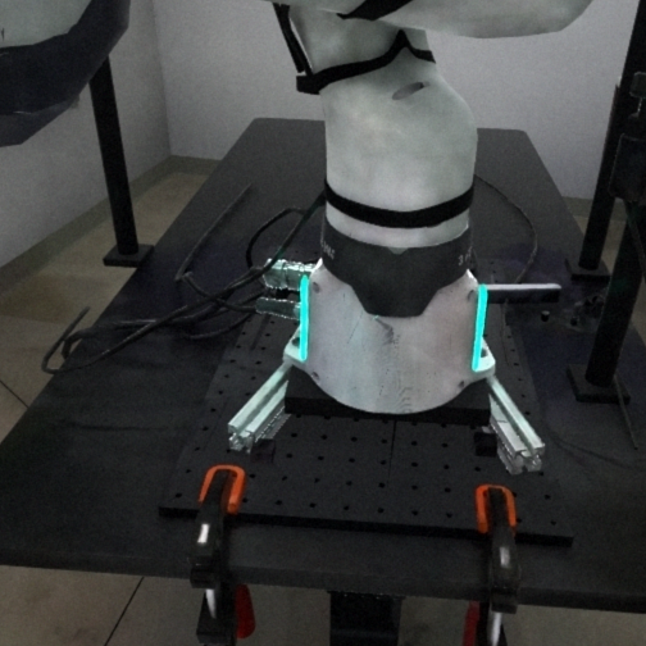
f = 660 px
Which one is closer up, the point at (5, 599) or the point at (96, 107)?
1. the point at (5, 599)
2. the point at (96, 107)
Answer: 2. the point at (96, 107)
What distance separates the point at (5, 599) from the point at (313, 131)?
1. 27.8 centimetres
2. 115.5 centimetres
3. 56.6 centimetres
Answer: 2. 115.5 centimetres
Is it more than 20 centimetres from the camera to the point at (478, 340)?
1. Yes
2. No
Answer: 1. Yes
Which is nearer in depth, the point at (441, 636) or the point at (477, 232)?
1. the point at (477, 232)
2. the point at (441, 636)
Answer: 1. the point at (477, 232)
